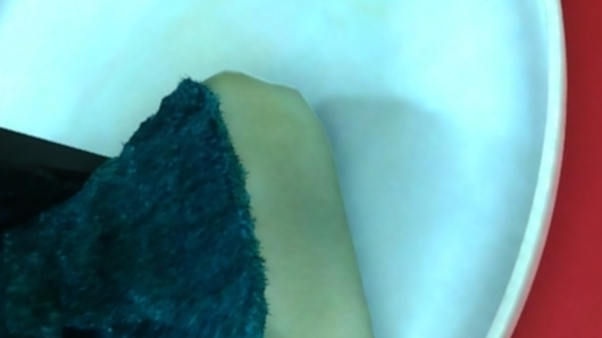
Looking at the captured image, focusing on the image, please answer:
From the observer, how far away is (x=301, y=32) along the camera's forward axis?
236mm

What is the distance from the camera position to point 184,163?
0.203m

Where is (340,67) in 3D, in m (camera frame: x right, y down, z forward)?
(0.007, -0.019, 0.229)

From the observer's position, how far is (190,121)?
0.664ft

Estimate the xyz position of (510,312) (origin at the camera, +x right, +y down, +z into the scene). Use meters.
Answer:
(0.030, 0.021, 0.175)

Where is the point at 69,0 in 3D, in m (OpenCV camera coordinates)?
(-0.054, -0.040, 0.277)

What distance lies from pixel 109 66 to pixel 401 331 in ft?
0.319

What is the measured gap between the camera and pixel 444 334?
0.202 m

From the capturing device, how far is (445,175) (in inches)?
8.27

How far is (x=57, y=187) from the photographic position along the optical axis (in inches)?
8.47

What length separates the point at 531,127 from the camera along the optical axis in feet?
0.666

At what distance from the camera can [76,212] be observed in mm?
217

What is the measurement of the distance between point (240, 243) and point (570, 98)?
0.061 m

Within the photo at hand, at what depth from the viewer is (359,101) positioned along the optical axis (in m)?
0.224

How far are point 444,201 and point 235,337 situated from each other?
46mm
